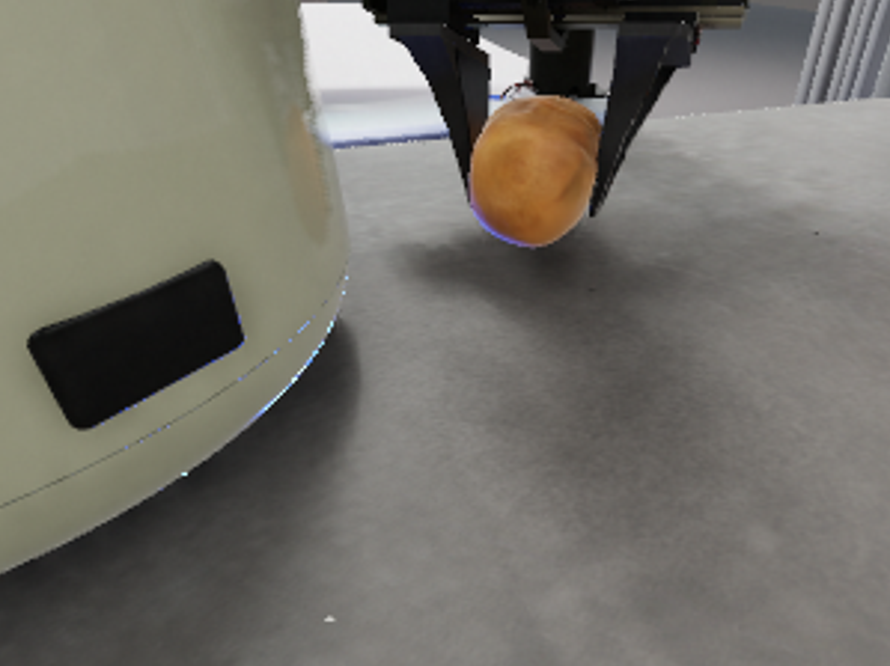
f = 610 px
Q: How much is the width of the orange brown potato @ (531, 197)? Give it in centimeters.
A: Close to 5.4 centimeters.
